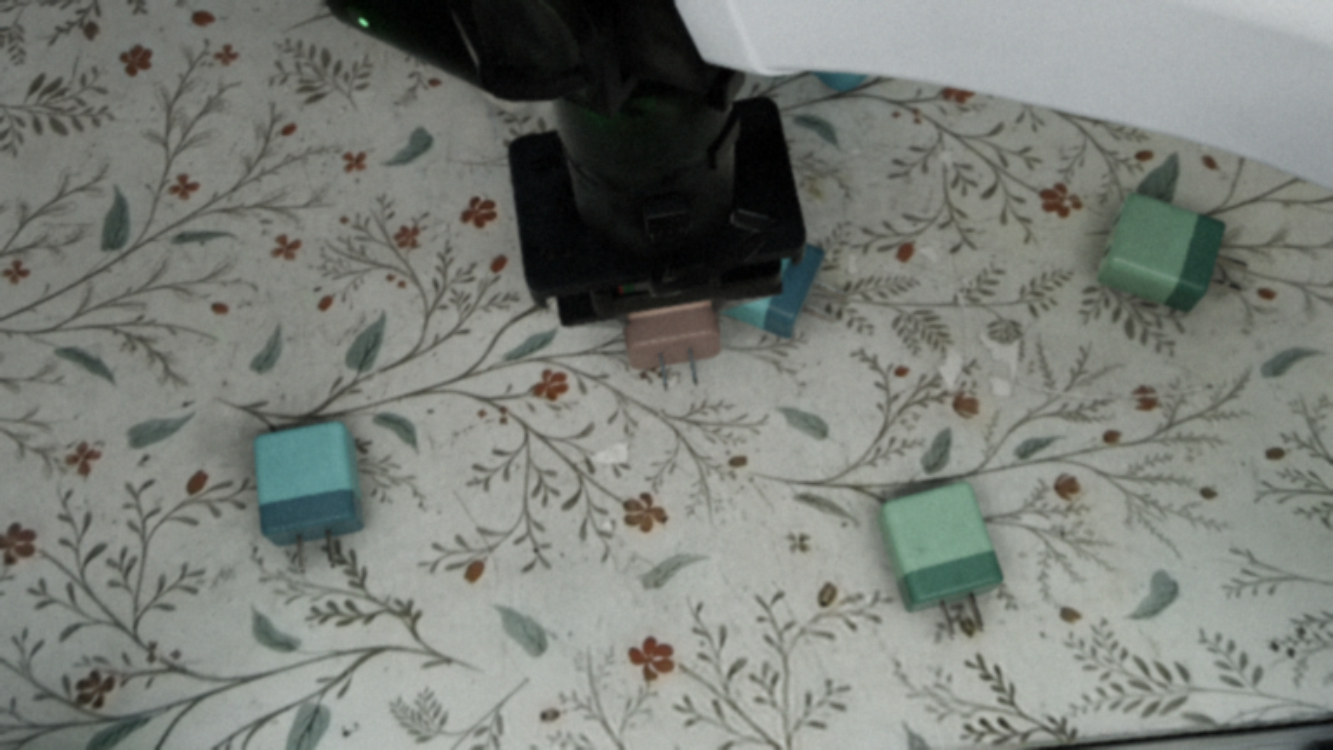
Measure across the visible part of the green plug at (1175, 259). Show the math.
Physical size ~ 4.4 cm
Edge pixels: (1161, 303), (1192, 210)
Size in pixels = sqrt((1192 - 1161)**2 + (303 - 210)**2) = 98 px
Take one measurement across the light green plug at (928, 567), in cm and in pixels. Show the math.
Physical size ~ 4.3 cm
Edge pixels: (895, 579), (992, 546)
Size in pixels = sqrt((992 - 895)**2 + (579 - 546)**2) = 102 px
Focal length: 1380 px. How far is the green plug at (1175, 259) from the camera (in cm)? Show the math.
Distance from the camera = focal length * physical size / size in pixels = 1380 * 4.4 / 98 = 62.0 cm
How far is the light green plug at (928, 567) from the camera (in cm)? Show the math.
Distance from the camera = focal length * physical size / size in pixels = 1380 * 4.3 / 102 = 58.2 cm
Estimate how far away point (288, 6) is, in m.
0.710
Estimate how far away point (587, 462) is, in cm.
62.2
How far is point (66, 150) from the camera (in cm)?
68.2
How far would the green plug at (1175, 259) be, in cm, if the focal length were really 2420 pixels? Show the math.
Distance from the camera = focal length * physical size / size in pixels = 2420 * 4.4 / 98 = 108.7 cm
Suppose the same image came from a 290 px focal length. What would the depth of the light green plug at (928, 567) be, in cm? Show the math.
Distance from the camera = focal length * physical size / size in pixels = 290 * 4.3 / 102 = 12.2 cm
